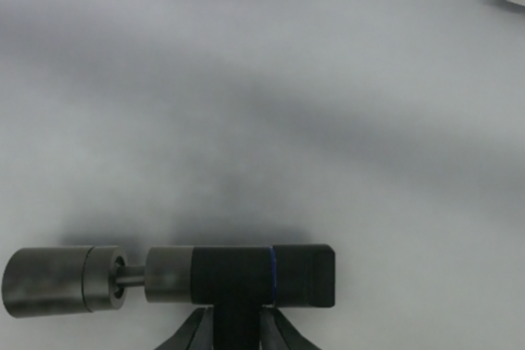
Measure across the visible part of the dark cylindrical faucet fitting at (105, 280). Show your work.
Real size ≈ 7.0 cm
Edge pixels: (2, 283), (190, 278)
Size in the image = √((190 - 2)² + (283 - 278)²) = 188 px
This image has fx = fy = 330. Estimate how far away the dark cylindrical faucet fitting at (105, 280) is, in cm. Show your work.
Distance from the camera = focal length × real size / size in the image = 330 × 7.0 / 188 = 12.3 cm
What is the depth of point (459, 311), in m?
0.17
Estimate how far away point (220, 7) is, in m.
0.18
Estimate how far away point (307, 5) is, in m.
0.18
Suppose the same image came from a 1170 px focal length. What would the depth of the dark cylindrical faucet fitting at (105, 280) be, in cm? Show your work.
Distance from the camera = focal length × real size / size in the image = 1170 × 7.0 / 188 = 43.6 cm
